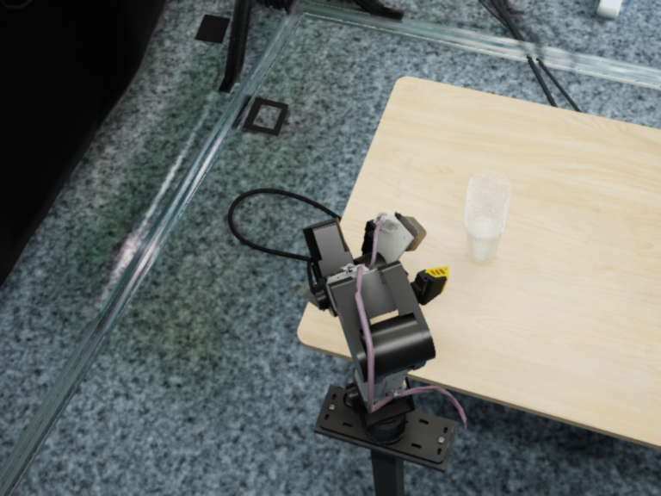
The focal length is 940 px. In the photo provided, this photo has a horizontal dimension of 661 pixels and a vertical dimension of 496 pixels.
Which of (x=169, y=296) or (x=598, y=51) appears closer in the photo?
(x=169, y=296)

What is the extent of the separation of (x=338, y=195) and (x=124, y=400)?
739 millimetres

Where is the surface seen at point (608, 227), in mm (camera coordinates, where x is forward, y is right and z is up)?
(1614, 477, 35)

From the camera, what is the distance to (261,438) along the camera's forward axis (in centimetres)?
209.4

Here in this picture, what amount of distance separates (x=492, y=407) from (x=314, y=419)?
399mm

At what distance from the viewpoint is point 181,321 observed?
7.416 feet

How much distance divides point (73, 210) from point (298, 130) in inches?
24.78

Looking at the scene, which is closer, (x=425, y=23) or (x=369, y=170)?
(x=369, y=170)

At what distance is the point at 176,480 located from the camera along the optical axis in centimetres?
205.9

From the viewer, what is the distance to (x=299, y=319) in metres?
2.240

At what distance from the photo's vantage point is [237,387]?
2163mm

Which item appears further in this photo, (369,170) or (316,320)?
(369,170)

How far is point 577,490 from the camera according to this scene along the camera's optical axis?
1985 mm

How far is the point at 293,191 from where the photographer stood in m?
2.432

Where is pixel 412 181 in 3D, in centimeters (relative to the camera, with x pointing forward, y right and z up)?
(169.3, 14.8, 12.0)

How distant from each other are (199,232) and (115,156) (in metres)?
0.354

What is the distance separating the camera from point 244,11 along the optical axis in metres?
2.541
